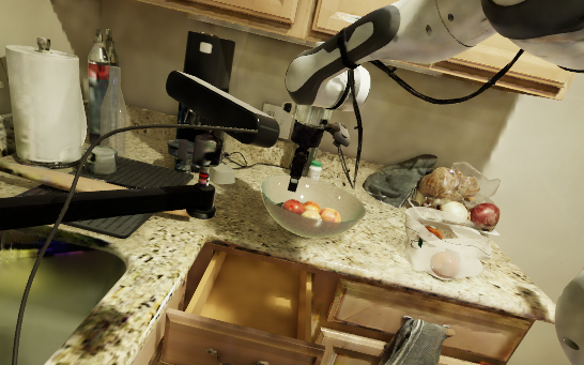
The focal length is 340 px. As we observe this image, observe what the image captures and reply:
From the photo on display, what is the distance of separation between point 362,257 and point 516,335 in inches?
17.57

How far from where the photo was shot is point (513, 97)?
4.215ft

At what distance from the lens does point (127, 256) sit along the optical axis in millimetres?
656

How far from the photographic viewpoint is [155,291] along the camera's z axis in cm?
57.7

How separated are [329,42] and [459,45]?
20.3 cm

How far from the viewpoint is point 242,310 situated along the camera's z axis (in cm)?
81.2

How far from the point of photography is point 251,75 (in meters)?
1.303

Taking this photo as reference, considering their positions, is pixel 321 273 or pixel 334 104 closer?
pixel 334 104

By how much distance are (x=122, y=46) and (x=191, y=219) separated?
86.1cm

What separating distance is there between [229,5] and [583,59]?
808 millimetres

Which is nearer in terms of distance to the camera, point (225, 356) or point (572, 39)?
point (572, 39)

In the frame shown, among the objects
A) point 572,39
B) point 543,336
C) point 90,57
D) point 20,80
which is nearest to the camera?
point 572,39

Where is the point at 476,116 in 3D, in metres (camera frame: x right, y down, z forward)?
(0.692, -0.247, 1.312)

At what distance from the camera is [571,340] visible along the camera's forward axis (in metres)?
0.251

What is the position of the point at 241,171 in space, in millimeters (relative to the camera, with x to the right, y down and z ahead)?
(-190, -38, 1240)

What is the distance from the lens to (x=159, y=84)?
4.363 feet

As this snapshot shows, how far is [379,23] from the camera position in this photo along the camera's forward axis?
0.520m
